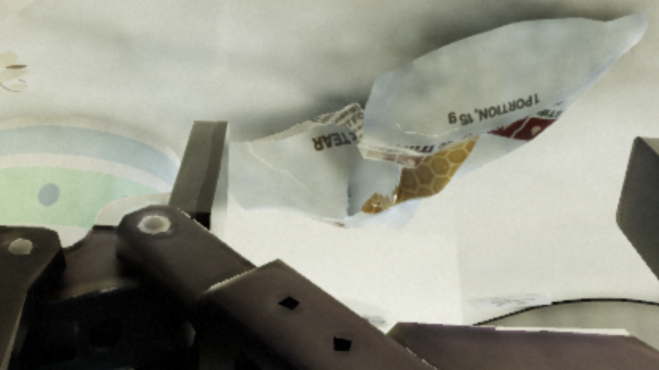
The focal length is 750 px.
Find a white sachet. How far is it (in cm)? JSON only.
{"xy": [445, 118], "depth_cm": 14.3}
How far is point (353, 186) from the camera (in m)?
0.19
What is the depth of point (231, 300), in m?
0.09
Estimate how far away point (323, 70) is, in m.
0.18
